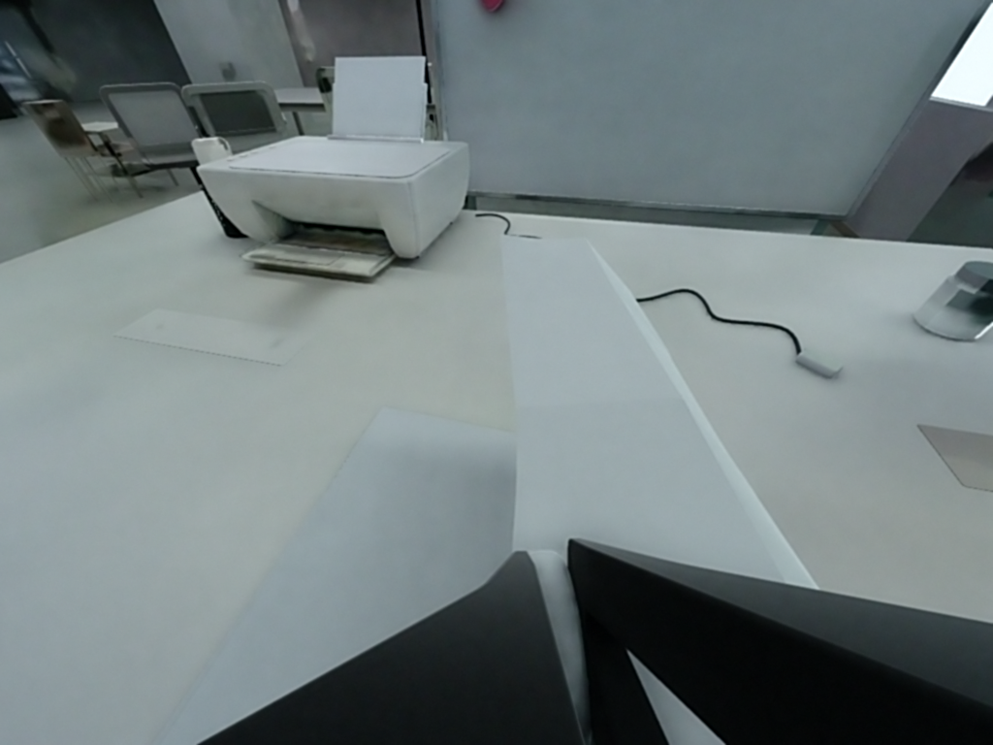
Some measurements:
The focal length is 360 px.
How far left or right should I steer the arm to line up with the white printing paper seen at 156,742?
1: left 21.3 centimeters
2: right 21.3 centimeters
1
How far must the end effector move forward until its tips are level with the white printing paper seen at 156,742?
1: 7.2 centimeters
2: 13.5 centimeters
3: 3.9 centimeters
2
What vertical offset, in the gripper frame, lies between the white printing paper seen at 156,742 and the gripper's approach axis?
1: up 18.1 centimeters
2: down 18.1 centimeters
2
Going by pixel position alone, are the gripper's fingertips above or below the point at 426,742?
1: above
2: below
1
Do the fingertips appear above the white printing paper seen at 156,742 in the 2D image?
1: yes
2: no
1
